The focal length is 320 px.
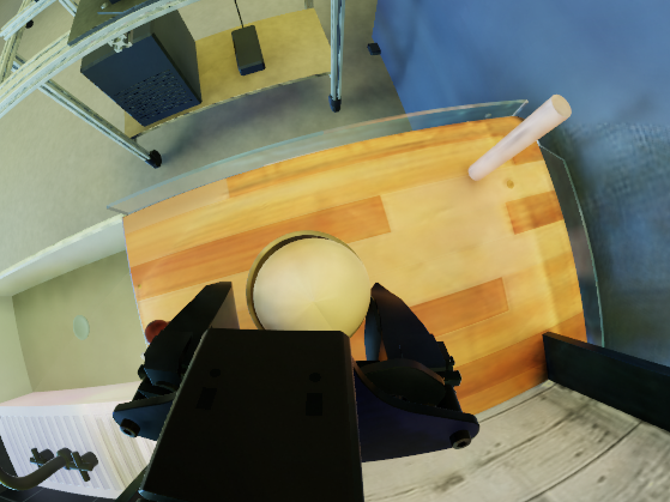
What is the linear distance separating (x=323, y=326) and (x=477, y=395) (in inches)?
8.34

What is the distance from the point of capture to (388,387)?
0.074 m

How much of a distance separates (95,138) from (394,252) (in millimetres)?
1082

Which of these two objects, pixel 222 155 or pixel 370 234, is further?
pixel 222 155

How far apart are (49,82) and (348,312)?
636 millimetres

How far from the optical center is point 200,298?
111mm

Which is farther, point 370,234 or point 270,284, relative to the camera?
point 370,234

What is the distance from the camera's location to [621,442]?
0.371 ft

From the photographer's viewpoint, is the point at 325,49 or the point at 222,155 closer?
the point at 325,49

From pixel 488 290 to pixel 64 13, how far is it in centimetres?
205.6

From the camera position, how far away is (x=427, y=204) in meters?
0.250

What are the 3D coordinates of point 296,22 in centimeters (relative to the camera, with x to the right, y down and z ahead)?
(-9.2, -58.2, 67.1)

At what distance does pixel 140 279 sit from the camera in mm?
241

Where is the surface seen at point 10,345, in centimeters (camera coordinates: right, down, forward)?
(-49.5, 14.0, 29.5)

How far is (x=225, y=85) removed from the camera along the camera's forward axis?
650 mm

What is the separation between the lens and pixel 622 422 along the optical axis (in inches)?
5.06

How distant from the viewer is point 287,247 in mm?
104
